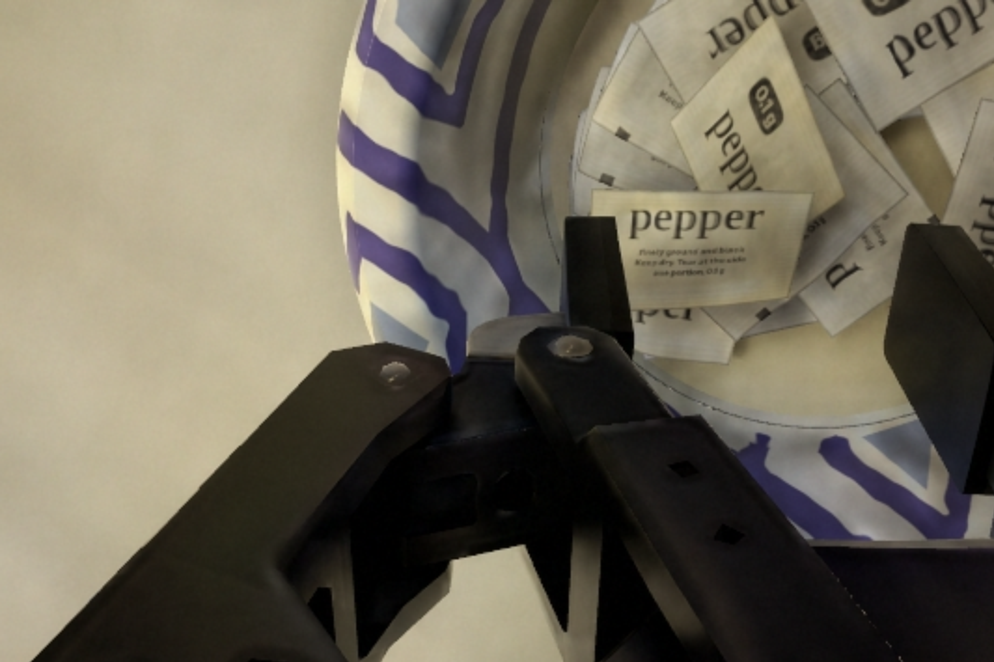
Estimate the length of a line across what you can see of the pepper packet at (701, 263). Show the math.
True size ~ 2.0 cm
Endpoints: (701, 307), (702, 190)
Apparent size = sqrt((702 - 701)**2 + (307 - 190)**2) = 117 px
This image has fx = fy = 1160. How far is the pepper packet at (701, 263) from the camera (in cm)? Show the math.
Distance = focal length * true size / apparent size = 1160 * 2.0 / 117 = 19.8 cm
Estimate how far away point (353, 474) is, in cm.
10.3
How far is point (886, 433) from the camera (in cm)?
21.1
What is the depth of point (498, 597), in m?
0.236
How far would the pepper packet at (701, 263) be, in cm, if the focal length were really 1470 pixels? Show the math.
Distance = focal length * true size / apparent size = 1470 * 2.0 / 117 = 25.1 cm
